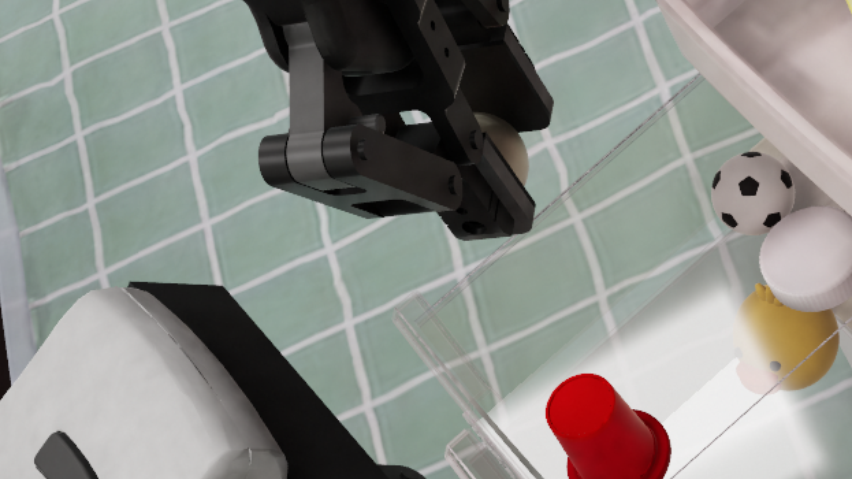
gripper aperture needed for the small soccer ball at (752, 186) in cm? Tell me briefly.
The true width of the small soccer ball at (752, 186) is 2.4 centimetres.
